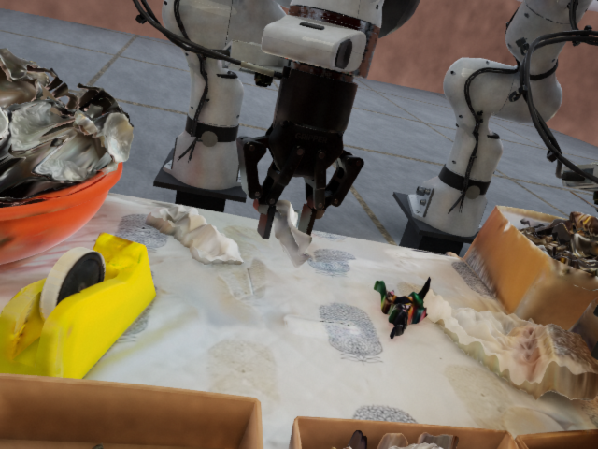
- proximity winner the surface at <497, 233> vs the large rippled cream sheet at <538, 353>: The large rippled cream sheet at <538, 353>.
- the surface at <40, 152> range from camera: 0.61 m.
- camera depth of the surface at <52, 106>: 0.65 m.
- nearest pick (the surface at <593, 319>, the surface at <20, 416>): The surface at <20, 416>.
